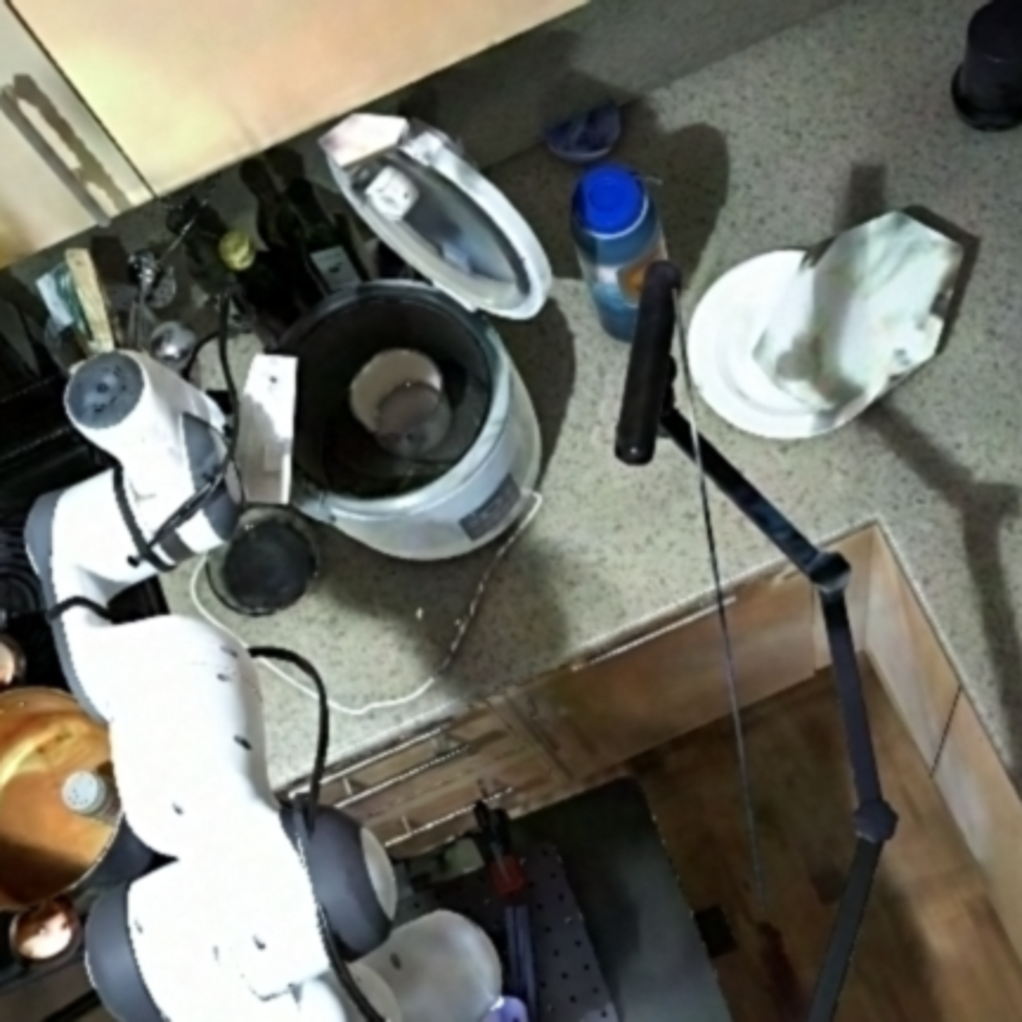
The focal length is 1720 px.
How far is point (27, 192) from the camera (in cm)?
139.4
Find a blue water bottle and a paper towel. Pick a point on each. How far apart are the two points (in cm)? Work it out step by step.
Blue water bottle: at (625, 225), depth ≈ 175.4 cm
Paper towel: at (885, 292), depth ≈ 190.7 cm
Difference across the image ≈ 30.3 cm
Depth difference = 190.7 - 175.4 = 15.3 cm
Total distance = sqrt(difference across the image^2 + depth difference^2) = sqrt(30.3^2 + 15.3^2) = 33.9 cm
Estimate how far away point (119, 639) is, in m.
1.266
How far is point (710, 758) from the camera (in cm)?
274.6
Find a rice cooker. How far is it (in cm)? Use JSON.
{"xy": [429, 223], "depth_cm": 175.4}
